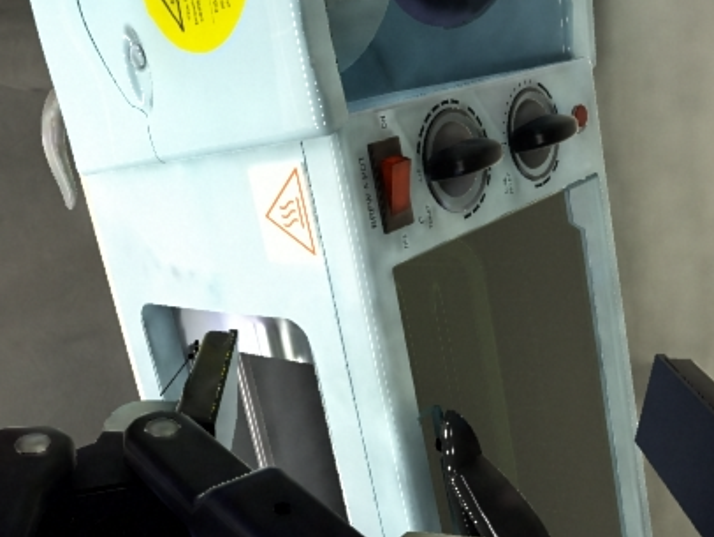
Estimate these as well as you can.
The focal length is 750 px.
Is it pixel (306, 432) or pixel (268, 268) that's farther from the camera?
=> Pixel (306, 432).
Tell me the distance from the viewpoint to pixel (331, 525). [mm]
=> 89 mm.
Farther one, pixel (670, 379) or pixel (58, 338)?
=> Pixel (58, 338).
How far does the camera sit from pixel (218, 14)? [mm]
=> 258 mm.
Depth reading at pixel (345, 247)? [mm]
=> 257 mm.
